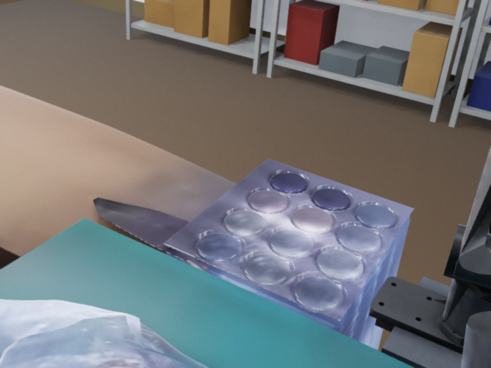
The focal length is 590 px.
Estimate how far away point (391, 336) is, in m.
0.60
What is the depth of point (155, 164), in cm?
105.3
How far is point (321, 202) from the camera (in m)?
0.90
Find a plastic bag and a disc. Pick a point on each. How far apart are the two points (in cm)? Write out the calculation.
Plastic bag: at (13, 319), depth ≈ 50.9 cm
Disc: at (351, 235), depth ≈ 82.5 cm
Difference across the image ≈ 35.1 cm
Depth difference = 82.5 - 50.9 = 31.6 cm
Total distance = √(difference across the image² + depth difference²) = √(35.1² + 31.6²) = 47.2 cm
